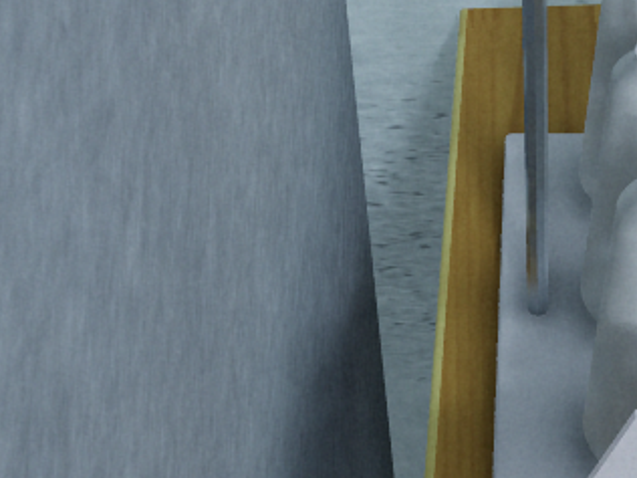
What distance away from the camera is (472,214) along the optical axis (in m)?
0.609

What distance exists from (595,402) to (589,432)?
0.050 feet

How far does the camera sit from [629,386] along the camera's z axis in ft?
1.531

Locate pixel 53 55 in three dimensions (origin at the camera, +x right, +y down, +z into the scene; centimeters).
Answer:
(-5.0, -3.5, 30.0)

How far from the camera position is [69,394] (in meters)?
0.314

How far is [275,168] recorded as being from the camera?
538 millimetres

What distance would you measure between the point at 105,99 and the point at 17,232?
0.200 ft

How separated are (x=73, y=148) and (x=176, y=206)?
0.285 ft

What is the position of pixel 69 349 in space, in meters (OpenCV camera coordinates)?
(-0.048, 0.021, 0.313)

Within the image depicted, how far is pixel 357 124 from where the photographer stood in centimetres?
76.1

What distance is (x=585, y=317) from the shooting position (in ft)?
1.821

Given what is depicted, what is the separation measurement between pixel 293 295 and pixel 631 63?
0.519 feet

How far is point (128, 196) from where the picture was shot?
35.4 cm

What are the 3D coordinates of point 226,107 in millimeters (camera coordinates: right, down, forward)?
(-26, -38, 458)

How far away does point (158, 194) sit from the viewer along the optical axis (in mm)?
381

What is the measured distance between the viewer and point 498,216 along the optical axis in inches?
23.90
